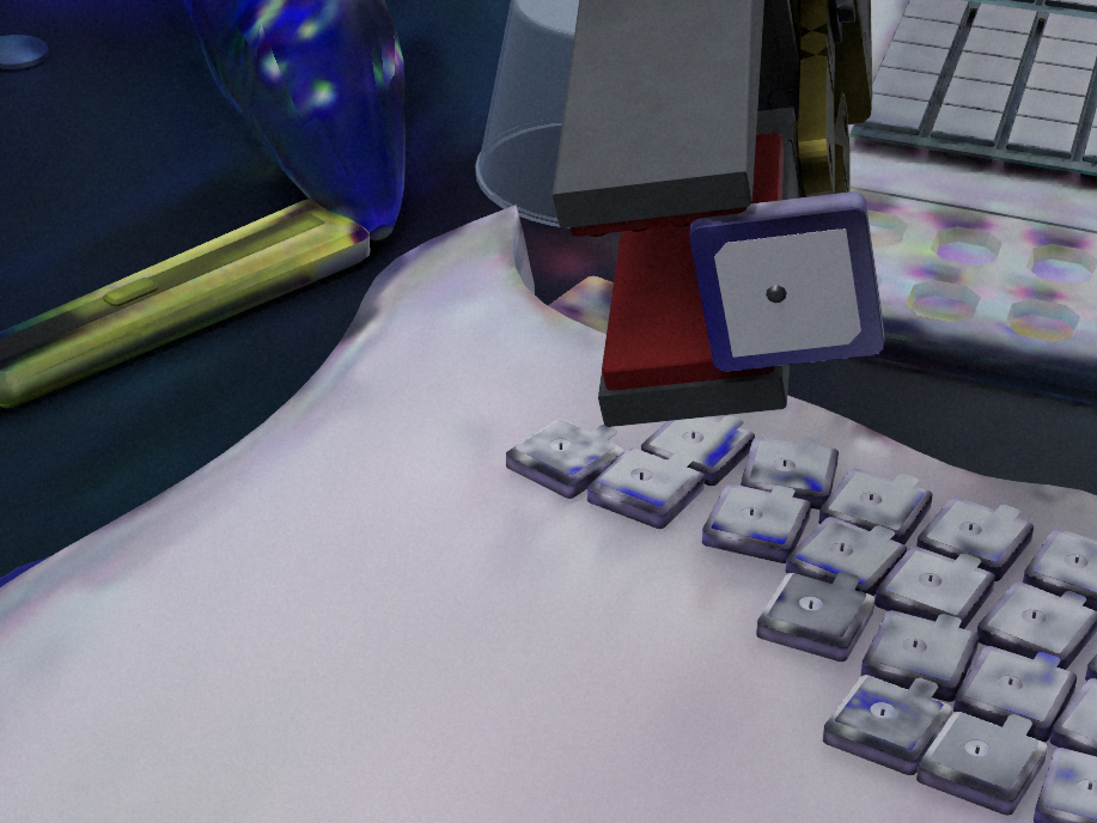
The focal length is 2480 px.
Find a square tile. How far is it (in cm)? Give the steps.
Pixel: (791, 270)
Endpoints: (699, 295), (875, 270)
Span in pixels = √((875 - 699)² + (295 - 270)²) = 178 px
True span ≈ 2.1 cm
Depth = focal length × true span / span in pixels = 2480 × 2.1 / 178 = 29.3 cm
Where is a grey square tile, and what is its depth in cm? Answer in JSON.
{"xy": [778, 628], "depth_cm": 53.9}
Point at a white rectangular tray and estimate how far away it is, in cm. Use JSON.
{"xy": [946, 180], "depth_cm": 78.6}
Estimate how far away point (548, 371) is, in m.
0.632
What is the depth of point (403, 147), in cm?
76.3
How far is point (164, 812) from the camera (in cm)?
49.1
